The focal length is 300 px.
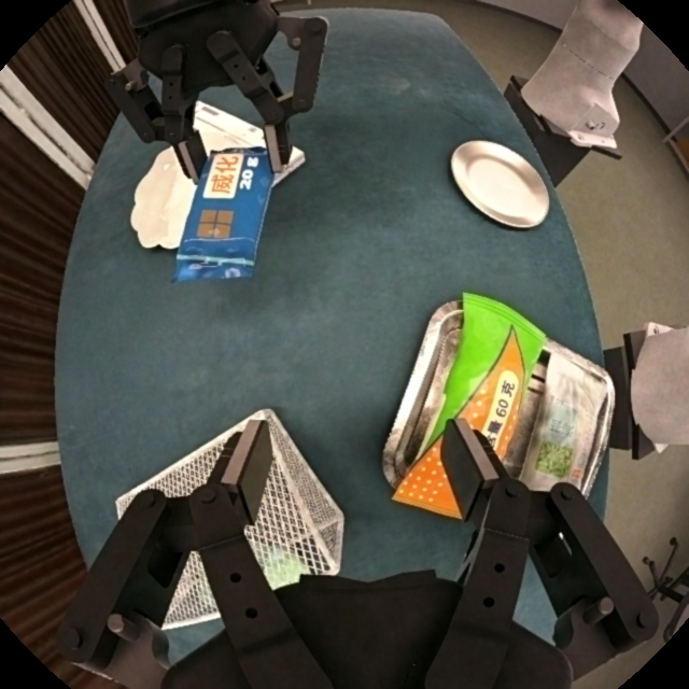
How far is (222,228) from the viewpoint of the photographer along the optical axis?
16.3 cm

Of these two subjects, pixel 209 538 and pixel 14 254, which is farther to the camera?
pixel 14 254

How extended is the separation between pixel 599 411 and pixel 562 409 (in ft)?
0.300

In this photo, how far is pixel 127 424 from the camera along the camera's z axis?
0.263 metres

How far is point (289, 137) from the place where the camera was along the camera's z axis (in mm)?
160

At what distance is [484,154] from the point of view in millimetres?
310

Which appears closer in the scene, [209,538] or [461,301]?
[209,538]

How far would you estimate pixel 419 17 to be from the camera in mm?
397

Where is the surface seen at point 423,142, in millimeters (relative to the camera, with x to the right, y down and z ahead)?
(100, -256, 316)

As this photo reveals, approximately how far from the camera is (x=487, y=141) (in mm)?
305

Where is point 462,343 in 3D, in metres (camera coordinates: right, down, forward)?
(0.099, 0.000, 0.242)

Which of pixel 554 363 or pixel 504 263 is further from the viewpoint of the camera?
pixel 504 263

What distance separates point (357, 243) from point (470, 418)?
0.195 metres

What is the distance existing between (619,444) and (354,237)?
43.8 cm

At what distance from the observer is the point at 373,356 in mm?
275

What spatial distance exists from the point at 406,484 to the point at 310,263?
221 millimetres

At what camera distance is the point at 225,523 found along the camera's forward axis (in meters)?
0.064
